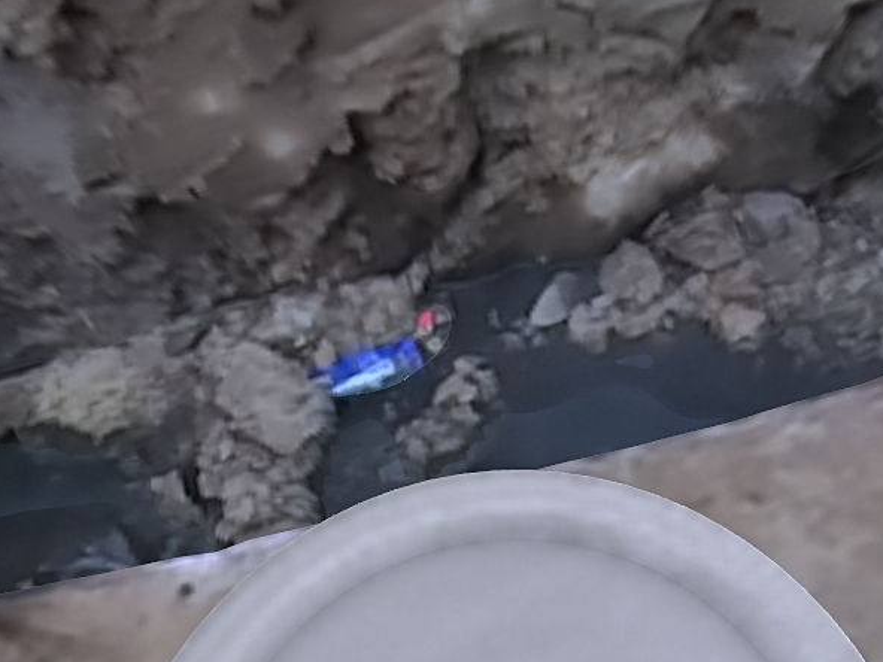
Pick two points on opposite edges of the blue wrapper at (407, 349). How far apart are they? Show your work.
Physical span ≈ 10.1 cm
Endpoints: (341, 395), (451, 320)
Span in pixels = √((451 - 341)² + (395 - 320)²) = 133 px
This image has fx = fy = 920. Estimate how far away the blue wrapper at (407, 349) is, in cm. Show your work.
Distance from the camera = focal length × physical span / span in pixels = 920 × 10.1 / 133 = 69.9 cm
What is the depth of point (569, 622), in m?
0.103
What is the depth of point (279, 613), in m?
0.102
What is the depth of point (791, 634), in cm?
10.0
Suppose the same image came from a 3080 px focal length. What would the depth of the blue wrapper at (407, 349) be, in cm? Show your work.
Distance from the camera = focal length × physical span / span in pixels = 3080 × 10.1 / 133 = 233.9 cm
